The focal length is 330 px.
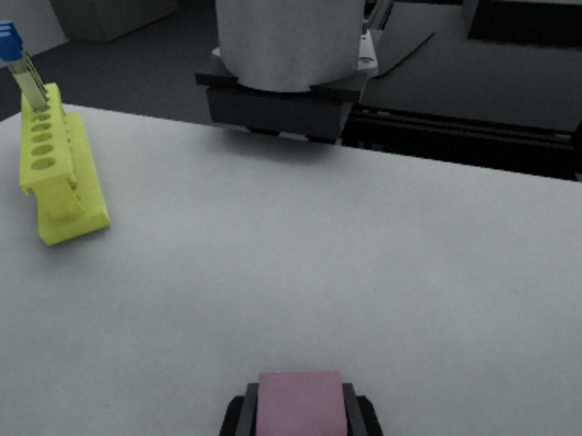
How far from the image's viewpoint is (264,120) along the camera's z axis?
13.49 inches

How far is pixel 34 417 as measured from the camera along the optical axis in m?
0.17

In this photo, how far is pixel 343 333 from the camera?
0.20 metres

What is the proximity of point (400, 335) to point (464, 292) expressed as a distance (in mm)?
57

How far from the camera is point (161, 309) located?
0.701ft

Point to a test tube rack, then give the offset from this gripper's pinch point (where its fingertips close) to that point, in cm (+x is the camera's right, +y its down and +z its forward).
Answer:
[62,220], offset (-17.6, -8.3, 11.0)

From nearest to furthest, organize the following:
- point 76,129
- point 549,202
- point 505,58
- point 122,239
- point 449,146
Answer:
1. point 122,239
2. point 549,202
3. point 76,129
4. point 449,146
5. point 505,58

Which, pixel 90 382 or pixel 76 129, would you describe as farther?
pixel 76 129

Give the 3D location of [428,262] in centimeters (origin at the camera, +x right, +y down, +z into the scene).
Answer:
(9.9, 3.2, 23.5)

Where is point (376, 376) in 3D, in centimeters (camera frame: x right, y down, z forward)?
(4.7, 8.7, 18.0)

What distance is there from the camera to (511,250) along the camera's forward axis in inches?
9.50

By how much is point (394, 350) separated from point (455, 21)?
0.85m

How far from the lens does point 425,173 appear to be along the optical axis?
0.31 metres

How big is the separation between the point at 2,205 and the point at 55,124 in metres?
0.08

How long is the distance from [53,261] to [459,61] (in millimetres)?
655

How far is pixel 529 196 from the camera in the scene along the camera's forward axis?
285 millimetres

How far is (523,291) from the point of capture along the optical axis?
0.22m
